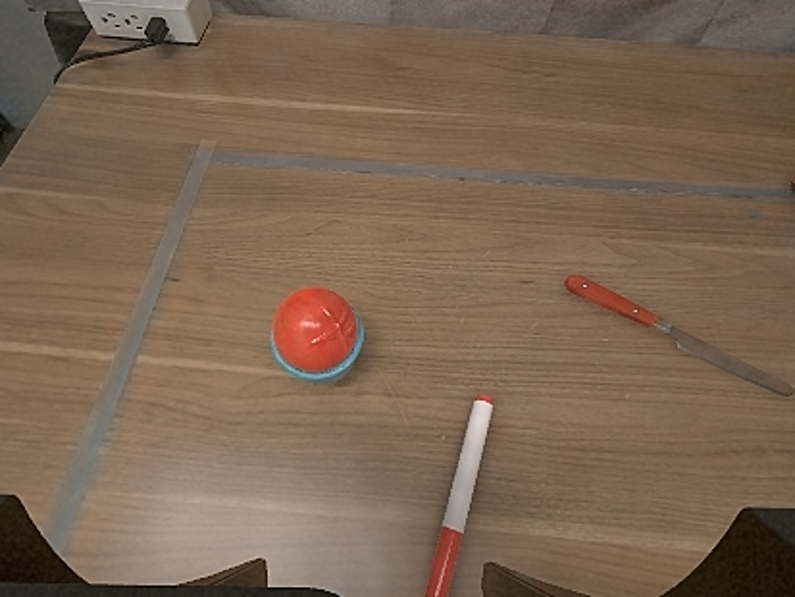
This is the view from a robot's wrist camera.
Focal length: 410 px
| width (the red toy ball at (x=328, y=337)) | 6cm |
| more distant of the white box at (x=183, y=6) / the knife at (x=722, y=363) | the white box |
